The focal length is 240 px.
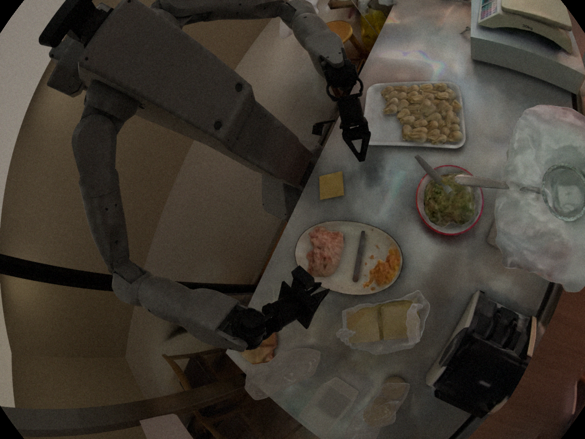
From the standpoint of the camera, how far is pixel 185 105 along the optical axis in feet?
1.55

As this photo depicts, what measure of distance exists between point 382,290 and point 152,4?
95.0cm

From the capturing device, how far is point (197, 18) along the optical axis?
502mm

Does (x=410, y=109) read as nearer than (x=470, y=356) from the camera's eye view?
No

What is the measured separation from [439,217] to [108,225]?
0.81 meters

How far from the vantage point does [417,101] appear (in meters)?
0.59

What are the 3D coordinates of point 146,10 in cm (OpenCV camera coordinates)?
(-30.6, -43.6, 29.4)

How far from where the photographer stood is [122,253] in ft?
1.85

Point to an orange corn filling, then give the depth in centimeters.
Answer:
(391, 263), 55.7 centimeters

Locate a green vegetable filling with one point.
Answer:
(462,207)

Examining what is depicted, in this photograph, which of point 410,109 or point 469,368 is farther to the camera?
point 410,109

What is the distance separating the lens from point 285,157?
87.8 centimetres

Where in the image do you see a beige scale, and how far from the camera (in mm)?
(478, 22), 395 mm

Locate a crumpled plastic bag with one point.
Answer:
(295, 372)

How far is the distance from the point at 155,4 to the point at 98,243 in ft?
2.14

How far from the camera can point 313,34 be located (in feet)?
1.64

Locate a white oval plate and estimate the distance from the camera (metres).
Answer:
(379, 245), 0.600 metres

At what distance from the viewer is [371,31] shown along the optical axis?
1.15 meters

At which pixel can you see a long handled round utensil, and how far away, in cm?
[553,182], 26.9 cm

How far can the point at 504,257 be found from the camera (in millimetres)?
296

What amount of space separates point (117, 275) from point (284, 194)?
35.48 inches

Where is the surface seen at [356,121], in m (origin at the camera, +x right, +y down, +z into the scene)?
(0.147, -0.225, 0.507)

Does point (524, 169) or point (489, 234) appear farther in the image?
point (489, 234)
